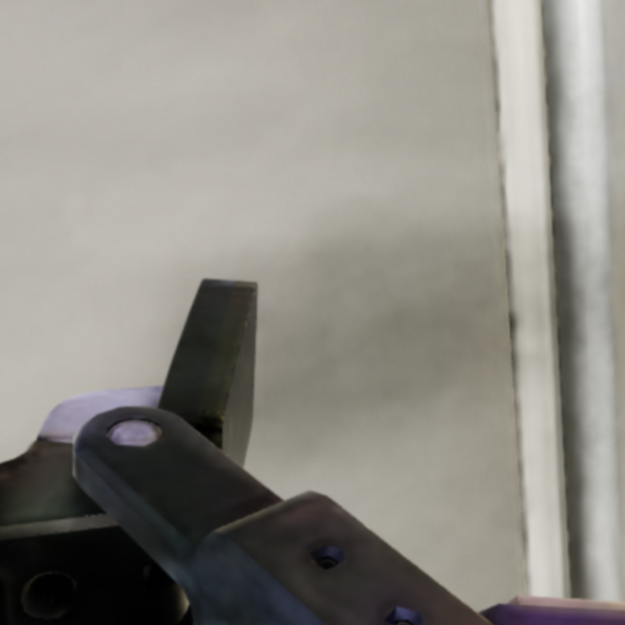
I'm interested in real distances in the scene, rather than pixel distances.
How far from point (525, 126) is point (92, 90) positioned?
11.5cm

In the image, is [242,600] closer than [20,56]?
Yes

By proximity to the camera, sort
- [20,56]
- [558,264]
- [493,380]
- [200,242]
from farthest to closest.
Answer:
[558,264], [493,380], [200,242], [20,56]

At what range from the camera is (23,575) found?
0.111 metres

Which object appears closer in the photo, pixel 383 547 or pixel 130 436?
pixel 383 547

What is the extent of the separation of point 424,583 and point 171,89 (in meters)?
0.122

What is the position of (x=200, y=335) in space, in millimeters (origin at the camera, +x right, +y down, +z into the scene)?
(-13, 3, 140)

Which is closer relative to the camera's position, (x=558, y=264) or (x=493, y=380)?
(x=493, y=380)

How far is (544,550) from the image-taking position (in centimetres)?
29.4

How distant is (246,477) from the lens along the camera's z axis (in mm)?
109

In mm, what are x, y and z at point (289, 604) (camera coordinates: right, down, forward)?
(-2, 21, 87)

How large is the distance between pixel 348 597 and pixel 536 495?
20.9 cm

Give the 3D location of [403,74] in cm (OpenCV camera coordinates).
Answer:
(1.8, -4.7, 23.3)

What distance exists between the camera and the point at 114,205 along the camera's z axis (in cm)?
18.9

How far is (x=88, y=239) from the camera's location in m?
0.186

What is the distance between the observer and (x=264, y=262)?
21.3cm

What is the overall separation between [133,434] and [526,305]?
174 mm

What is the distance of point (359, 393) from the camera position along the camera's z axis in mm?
237

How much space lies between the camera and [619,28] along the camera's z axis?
28.4 cm

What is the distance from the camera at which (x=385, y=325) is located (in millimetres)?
240

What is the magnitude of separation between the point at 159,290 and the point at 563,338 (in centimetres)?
14.3

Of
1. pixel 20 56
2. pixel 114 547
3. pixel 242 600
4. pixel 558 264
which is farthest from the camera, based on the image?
pixel 558 264

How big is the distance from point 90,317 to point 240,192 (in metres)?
0.036
